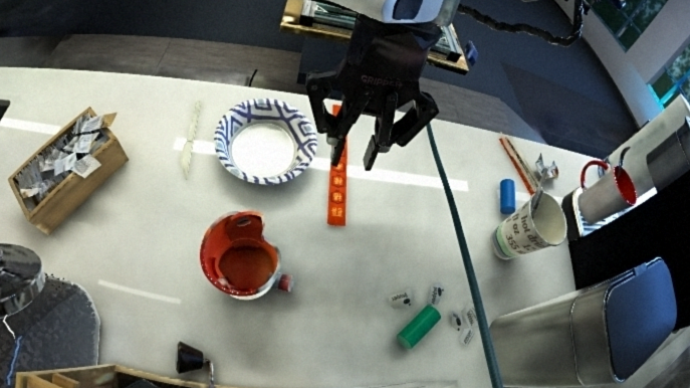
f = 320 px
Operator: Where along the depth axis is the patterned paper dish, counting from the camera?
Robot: About 49.1 centimeters from the camera.
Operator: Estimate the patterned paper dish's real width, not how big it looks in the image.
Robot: Probably around 15.0 centimeters.
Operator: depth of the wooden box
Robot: Around 30.6 centimeters.
